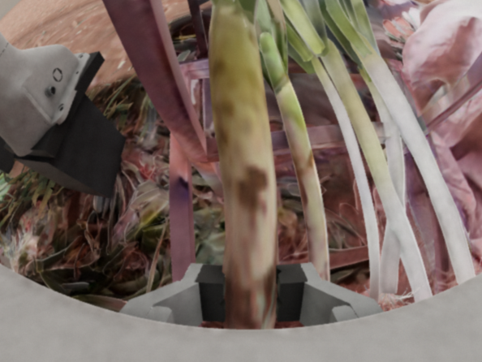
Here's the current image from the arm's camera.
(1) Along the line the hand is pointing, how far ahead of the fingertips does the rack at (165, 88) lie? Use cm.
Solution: It's 4.1 cm.
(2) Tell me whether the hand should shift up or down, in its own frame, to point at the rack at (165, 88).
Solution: Move up.
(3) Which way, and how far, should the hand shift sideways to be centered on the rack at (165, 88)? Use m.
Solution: About 0.052 m left.
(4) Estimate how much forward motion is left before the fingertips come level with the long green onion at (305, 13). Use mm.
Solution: About 168 mm.
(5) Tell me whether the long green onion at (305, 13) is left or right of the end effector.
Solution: Right, that's it.
